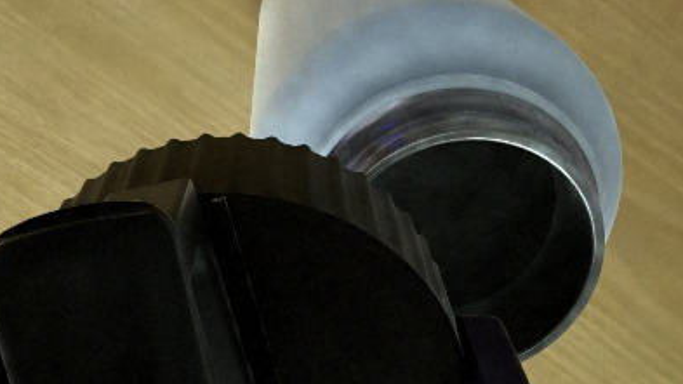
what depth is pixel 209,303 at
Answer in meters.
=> 0.101 meters
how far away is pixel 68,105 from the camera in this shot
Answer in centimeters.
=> 38.7 centimeters
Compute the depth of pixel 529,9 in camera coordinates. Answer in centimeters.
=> 38.7 centimeters
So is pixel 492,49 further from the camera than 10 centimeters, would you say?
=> yes
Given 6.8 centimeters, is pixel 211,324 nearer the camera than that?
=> no
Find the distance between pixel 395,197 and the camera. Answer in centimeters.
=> 30.6 centimeters
